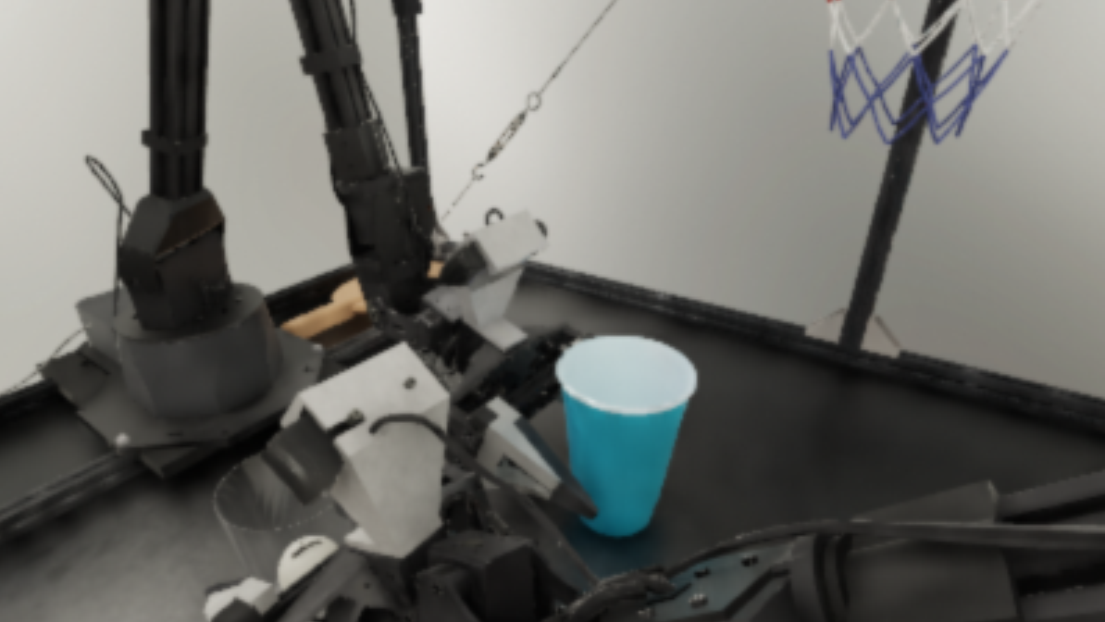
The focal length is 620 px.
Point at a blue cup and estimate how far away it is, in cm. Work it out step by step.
Location: (614, 465)
Edges: (626, 336), (626, 535)
Size in pixels = 535 - 336 = 199 px
Actual size ~ 13.6 cm
Distance = focal length * actual size / size in pixels = 620 * 13.6 / 199 = 42.4 cm
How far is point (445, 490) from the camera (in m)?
0.326
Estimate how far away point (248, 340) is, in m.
0.535
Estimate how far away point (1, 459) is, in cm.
53.2
